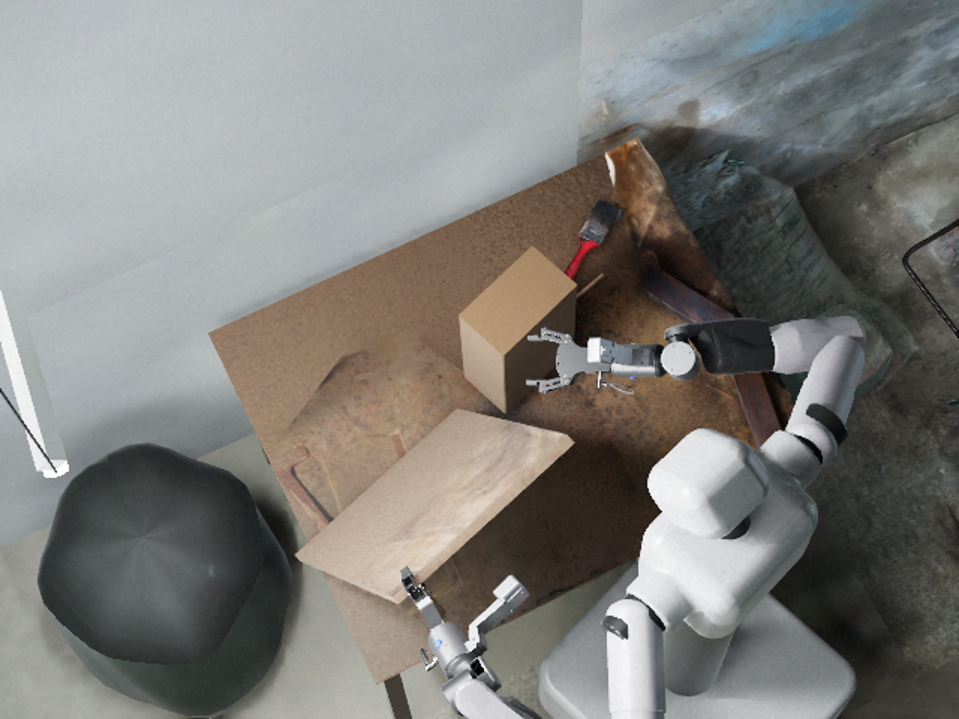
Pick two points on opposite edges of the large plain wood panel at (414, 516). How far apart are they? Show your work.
Physical size: about 42.3 cm
Endpoints: (344, 580), (519, 422)
Apparent size = sqrt((519 - 344)^2 + (580 - 422)^2) = 236 px
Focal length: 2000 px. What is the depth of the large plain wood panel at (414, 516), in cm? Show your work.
Distance = focal length * physical size / apparent size = 2000 * 42.3 / 236 = 358.5 cm
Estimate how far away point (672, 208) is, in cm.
406.1
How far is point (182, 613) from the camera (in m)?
3.92
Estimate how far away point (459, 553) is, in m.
3.80
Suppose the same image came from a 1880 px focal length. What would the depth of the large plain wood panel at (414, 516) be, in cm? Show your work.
Distance = focal length * physical size / apparent size = 1880 * 42.3 / 236 = 337.0 cm
